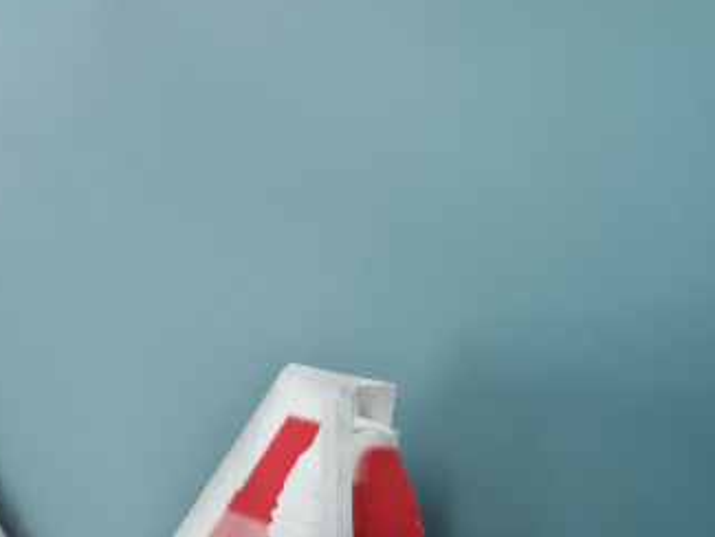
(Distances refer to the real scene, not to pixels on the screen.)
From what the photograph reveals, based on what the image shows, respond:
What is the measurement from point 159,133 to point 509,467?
10.0 cm

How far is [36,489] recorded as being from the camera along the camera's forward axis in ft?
0.981

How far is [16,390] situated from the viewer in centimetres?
30.2

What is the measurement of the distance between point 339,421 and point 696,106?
87 mm

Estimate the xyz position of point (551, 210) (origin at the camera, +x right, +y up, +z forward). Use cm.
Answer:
(3.4, 1.0, 24.2)

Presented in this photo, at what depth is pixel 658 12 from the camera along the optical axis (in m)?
0.233

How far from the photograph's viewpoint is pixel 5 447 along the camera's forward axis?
30.3 cm

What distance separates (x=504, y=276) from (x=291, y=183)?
4.8cm

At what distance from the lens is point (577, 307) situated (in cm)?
24.0

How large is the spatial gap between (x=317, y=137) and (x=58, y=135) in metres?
0.065

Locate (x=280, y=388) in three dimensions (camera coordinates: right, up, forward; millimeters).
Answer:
(-13, -20, 235)

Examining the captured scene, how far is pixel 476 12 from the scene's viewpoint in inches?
9.82

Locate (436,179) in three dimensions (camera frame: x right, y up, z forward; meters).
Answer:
(0.015, 0.016, 0.253)

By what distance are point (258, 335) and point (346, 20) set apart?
63 millimetres

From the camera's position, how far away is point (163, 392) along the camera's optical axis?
283 mm

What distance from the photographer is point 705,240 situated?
229 mm

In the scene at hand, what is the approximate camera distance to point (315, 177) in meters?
0.265
